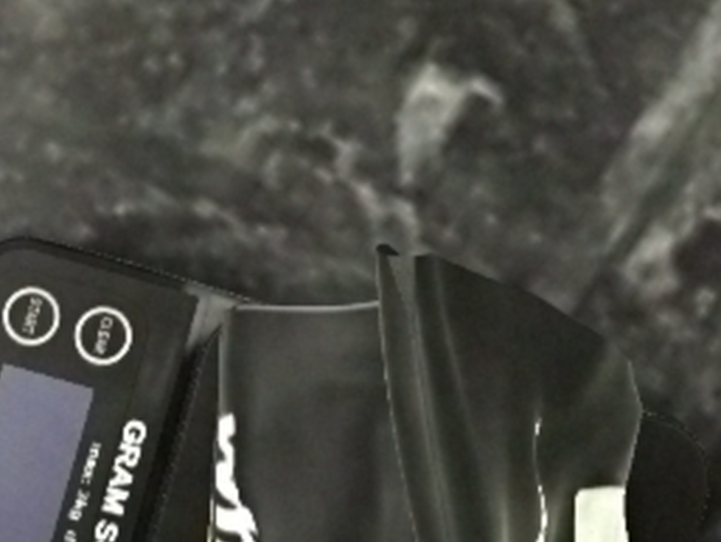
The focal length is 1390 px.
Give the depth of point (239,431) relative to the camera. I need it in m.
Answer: 0.200 metres
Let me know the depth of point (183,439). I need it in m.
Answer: 0.338 metres
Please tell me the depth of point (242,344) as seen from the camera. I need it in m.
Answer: 0.199 metres
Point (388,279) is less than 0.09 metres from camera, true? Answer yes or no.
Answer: No
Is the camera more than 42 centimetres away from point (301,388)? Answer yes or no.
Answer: No
